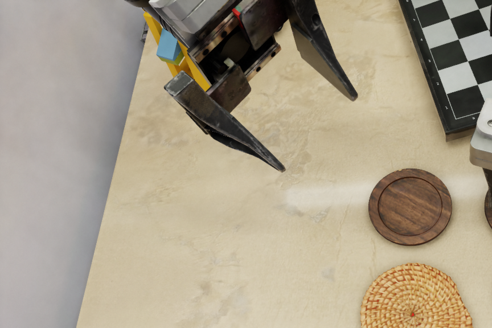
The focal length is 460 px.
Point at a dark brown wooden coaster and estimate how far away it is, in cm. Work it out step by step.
Position in the image: (413, 212)
Opposite edges: (368, 207), (451, 207)
Apparent size = 451 − 368 = 83 px
Actual size ≈ 9.0 cm
Depth = focal length × actual size / apparent size = 460 × 9.0 / 83 = 49.9 cm
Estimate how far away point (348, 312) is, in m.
0.496
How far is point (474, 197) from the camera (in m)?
0.505
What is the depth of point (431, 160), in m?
0.538
